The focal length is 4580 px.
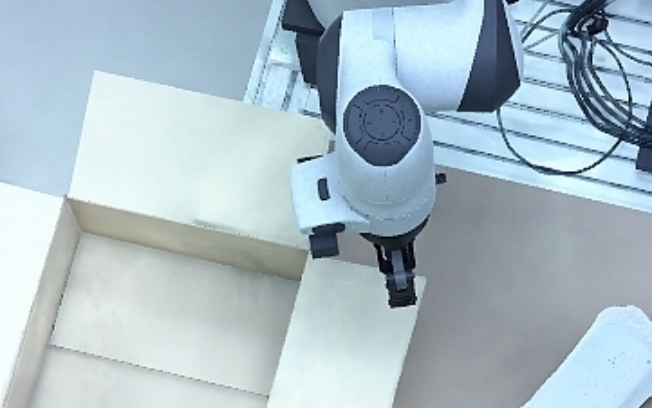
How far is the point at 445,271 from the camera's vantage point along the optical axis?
4.592 metres

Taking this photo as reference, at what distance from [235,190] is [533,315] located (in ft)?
1.073

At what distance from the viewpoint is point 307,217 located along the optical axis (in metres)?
4.142

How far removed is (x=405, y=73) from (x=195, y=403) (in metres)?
0.623

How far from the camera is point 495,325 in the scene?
4.571 m

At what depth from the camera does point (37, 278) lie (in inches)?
177.49

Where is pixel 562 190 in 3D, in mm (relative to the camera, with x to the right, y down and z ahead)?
(246, -14, 4767)

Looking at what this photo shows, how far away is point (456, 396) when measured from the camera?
455.1 cm

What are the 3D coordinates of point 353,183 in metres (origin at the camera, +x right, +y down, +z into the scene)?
(0.024, -0.018, 4.056)

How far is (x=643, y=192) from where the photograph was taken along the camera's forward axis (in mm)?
4764

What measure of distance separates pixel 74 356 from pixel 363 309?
0.318 m

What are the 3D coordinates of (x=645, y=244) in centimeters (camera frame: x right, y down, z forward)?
(32.0, 4.1, 458.6)

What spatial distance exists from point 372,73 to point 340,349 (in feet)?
1.615

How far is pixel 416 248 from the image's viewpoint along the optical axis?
15.099 ft

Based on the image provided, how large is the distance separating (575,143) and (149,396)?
549 mm

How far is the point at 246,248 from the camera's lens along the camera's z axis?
4543 mm

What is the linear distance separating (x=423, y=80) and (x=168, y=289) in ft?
2.026

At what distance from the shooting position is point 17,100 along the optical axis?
5643mm
